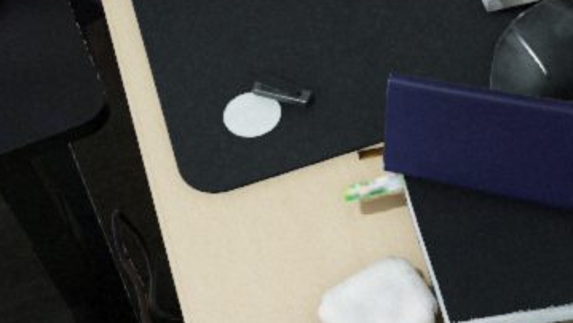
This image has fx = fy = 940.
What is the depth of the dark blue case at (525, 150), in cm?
56.9
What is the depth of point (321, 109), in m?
0.634
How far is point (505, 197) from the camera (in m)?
0.555
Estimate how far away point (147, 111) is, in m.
0.638
